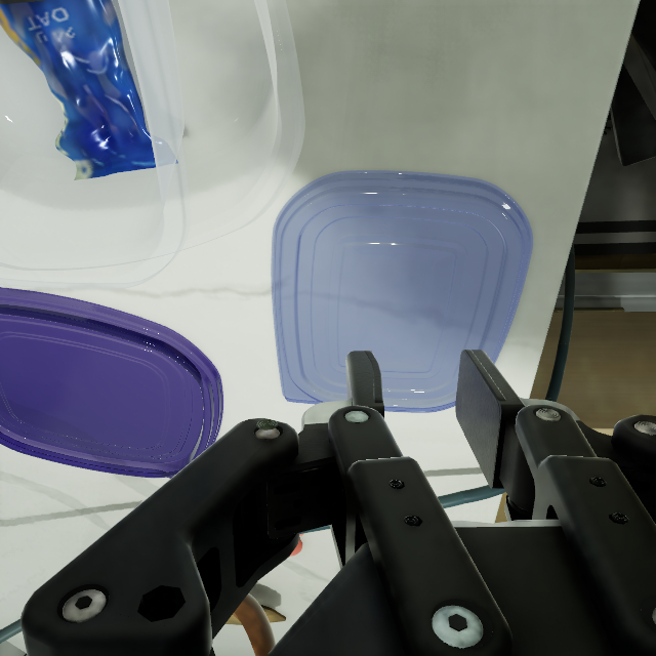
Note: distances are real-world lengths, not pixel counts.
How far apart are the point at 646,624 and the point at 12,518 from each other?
0.57 metres

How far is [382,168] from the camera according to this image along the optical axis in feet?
0.79

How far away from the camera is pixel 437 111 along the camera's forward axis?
8.66 inches

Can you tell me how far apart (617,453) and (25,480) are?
473mm

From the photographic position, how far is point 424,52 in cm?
20.5

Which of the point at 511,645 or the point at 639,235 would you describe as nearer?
the point at 511,645

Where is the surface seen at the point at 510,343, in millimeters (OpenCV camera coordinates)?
(97, 8, 309)

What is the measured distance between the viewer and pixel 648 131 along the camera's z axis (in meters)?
1.03

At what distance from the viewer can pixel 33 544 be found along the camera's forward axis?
56.6 cm

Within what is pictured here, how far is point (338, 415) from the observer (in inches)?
4.75

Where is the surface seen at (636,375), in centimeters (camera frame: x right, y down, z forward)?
(28.7, 4.4, 54.1)

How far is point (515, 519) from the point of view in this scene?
125mm

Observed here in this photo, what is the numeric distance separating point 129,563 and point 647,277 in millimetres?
1373

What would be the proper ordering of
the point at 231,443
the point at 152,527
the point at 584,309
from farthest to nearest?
the point at 584,309
the point at 231,443
the point at 152,527

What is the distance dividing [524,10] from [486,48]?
1.6cm

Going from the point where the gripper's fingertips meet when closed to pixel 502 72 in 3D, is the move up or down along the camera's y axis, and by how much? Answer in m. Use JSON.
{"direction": "up", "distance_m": 0.107}

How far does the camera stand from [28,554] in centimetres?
58.5

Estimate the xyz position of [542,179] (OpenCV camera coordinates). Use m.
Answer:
(0.088, -0.060, 0.237)

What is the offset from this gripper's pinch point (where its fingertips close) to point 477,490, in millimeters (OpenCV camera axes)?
(73, 92, 215)

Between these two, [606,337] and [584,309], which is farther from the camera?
[584,309]

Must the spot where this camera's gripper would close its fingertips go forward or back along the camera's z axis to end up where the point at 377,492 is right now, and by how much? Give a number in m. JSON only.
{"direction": "back", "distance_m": 0.078}

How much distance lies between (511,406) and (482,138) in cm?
13.4

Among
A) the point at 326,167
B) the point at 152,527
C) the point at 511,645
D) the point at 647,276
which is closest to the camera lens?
the point at 511,645

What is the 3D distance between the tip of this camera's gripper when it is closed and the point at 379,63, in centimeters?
11.8

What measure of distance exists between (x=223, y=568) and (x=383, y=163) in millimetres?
180

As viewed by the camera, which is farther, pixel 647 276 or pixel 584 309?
pixel 647 276

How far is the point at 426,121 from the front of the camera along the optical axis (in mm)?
223
